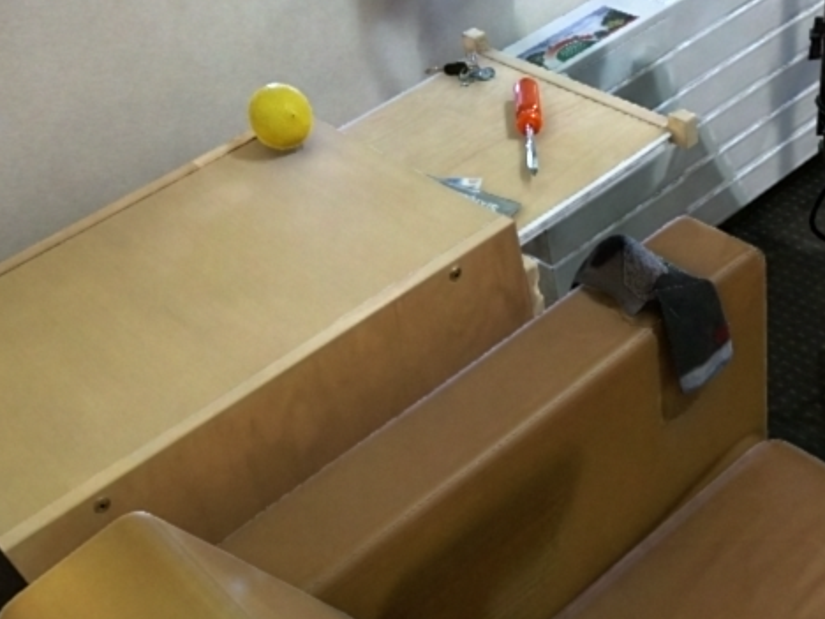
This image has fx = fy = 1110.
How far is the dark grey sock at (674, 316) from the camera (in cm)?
106.6
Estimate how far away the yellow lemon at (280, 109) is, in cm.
116.1
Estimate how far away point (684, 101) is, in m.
1.751
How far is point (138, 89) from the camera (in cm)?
126.4
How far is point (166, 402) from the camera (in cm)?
96.4
